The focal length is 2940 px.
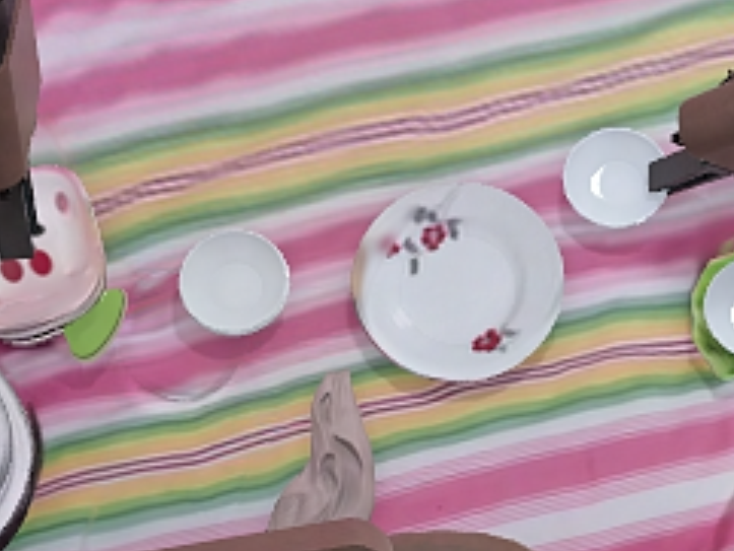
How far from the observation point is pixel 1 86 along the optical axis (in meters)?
1.790

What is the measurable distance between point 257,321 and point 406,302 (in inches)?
4.34

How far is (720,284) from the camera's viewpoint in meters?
2.123

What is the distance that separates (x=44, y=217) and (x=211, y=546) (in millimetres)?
871

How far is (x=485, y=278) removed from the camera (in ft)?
7.061

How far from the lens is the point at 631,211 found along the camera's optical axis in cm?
214.8

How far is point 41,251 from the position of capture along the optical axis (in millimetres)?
2132

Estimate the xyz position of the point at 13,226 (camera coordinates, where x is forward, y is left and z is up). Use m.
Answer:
(1.905, 0.226, 0.031)

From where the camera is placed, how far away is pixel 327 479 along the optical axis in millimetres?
2097

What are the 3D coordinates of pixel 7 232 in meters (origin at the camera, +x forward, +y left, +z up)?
(1.908, 0.230, 0.028)

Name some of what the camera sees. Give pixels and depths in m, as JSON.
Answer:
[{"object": "small white dish", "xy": [592, 162], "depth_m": 2.164}]

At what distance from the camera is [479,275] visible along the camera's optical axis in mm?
2153

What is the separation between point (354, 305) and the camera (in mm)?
2131
